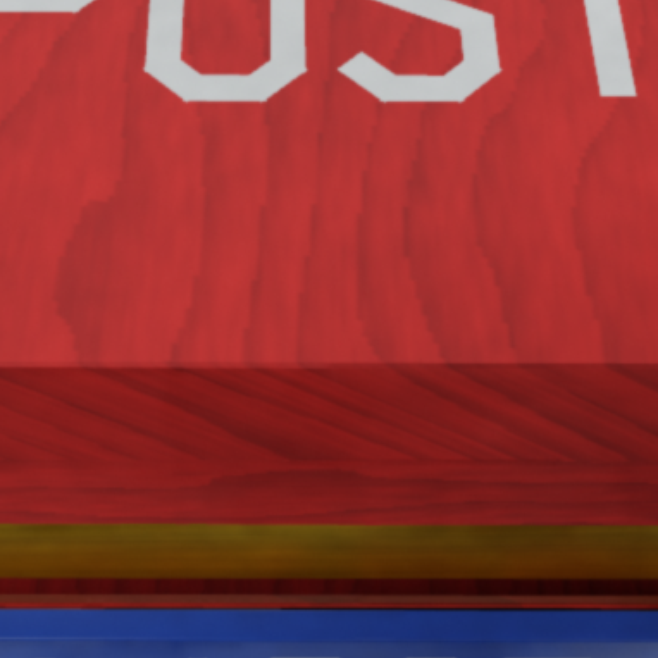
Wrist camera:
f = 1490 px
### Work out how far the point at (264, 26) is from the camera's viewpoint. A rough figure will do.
13 cm.

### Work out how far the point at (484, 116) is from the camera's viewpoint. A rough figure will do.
13 cm.

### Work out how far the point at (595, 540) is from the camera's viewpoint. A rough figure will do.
15 cm.

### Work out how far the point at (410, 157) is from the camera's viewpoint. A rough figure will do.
13 cm.

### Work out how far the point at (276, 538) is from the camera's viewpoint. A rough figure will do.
15 cm.

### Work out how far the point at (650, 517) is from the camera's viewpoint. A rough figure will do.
13 cm.

